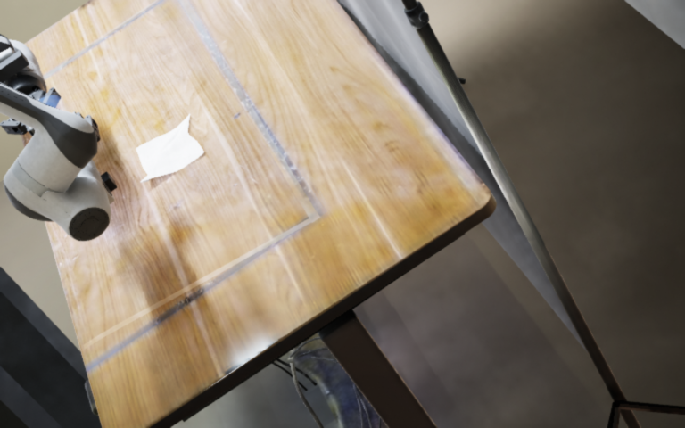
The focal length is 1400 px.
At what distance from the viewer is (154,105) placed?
2925 millimetres

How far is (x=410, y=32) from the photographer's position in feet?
7.605

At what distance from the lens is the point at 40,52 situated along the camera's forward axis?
10.992ft

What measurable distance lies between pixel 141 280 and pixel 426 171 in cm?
56.4

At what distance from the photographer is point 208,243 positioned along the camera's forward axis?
98.54 inches

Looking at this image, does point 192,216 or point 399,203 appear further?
point 192,216

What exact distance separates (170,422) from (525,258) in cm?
76.8

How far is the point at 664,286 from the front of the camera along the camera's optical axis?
10.225 feet

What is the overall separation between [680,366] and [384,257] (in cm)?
97.7

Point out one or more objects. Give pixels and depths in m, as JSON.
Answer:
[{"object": "white tissue", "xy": [166, 154], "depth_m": 2.759}]

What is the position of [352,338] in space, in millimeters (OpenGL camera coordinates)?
(17, -203, -2287)

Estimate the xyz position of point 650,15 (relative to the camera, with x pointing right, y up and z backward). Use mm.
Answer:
(821, 529, -3741)

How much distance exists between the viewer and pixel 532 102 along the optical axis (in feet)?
12.398

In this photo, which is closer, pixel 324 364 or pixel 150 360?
pixel 150 360

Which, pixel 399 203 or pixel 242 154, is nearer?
pixel 399 203

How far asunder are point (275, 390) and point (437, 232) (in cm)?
134.9

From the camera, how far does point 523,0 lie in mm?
4125

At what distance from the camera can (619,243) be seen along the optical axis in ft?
10.732
